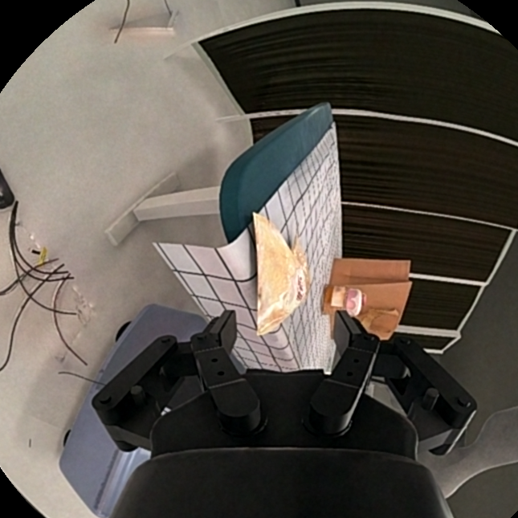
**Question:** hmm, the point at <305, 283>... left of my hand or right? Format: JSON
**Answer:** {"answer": "right"}

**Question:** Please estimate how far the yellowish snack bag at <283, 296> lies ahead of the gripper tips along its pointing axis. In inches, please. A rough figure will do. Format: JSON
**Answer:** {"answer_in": 3}

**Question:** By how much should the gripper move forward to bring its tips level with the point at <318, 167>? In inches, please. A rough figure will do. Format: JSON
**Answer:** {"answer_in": 12}

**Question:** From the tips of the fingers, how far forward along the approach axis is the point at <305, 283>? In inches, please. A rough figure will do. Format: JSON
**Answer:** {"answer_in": 5}

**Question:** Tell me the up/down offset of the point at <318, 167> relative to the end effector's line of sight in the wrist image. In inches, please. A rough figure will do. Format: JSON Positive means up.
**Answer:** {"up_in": 7}

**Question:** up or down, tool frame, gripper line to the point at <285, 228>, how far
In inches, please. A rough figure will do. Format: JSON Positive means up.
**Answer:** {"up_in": 2}

